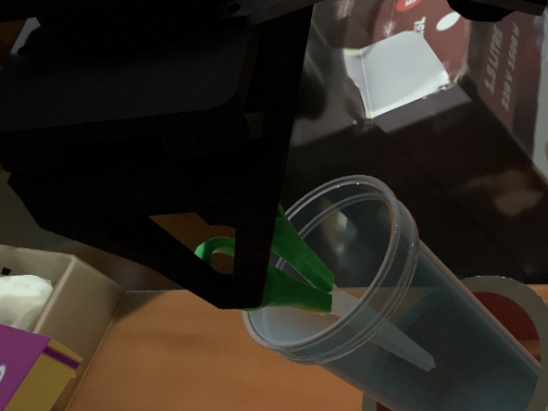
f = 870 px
From where this photo was taken, how far away is pixel x=521, y=172? Write numbers in words.
twenty-five inches
From where this photo was taken, how far away is pixel x=418, y=207? Write numbers in words.
twenty-seven inches
From where this photo was taken, how far away is pixel x=181, y=217? Write numbers in words.
thirty-four inches
From where this photo was taken, how far away is pixel x=392, y=114? Write numbers in words.
twenty-four inches
From where this photo was taken, how far away is pixel x=5, y=215? Write numbers in words.
thirty-six inches
From where this photo was taken, how far away is pixel x=32, y=173? Write numbers in words.
eight inches
Report the point-to-point distance between pixel x=236, y=69 and pixel x=521, y=172. Write numbers in words.
nineteen inches
